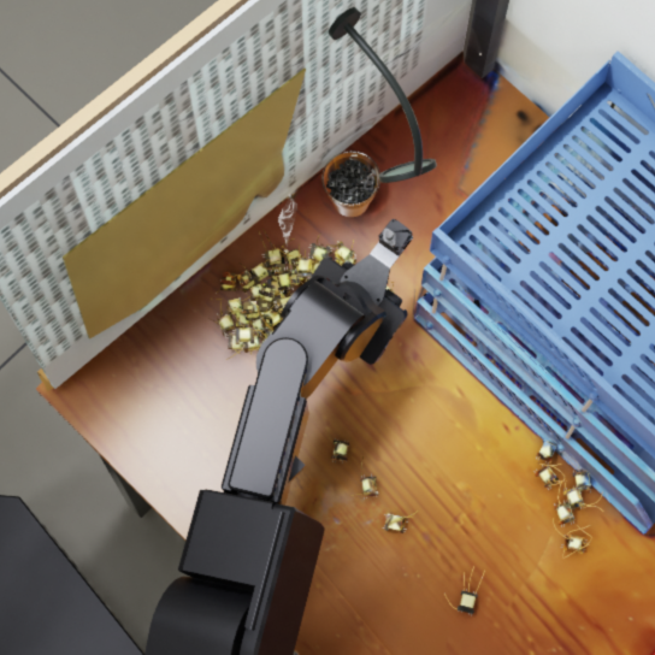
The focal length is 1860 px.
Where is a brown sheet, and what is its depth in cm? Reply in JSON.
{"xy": [131, 240], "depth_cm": 176.4}
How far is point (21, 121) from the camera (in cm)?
285.7
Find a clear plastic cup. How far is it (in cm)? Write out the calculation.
Position in the image: (352, 212)
Edges: (336, 154), (368, 205)
Span in the image = √((368 − 336)² + (205 − 154)²) = 60 px
Real span ≈ 6.5 cm
Depth = focal length × real span / span in the image = 1860 × 6.5 / 60 = 201.5 cm
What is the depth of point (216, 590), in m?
1.68
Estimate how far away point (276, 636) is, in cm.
166.6
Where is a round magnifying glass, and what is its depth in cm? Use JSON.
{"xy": [414, 166], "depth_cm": 180.0}
